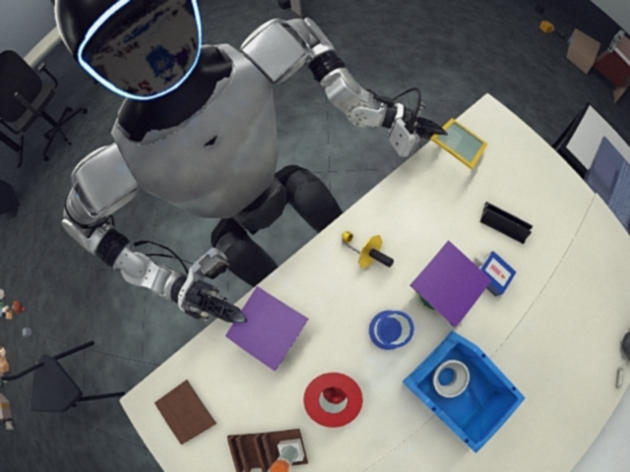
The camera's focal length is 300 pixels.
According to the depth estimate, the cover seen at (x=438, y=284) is 16.4 inches from the camera.
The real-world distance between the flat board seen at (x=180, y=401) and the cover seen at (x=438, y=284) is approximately 20.5 inches.
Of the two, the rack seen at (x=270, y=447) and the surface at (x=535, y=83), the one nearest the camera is the rack seen at (x=270, y=447).
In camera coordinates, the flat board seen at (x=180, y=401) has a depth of 18.8 inches.
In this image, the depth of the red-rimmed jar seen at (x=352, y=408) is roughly 15.3 inches.
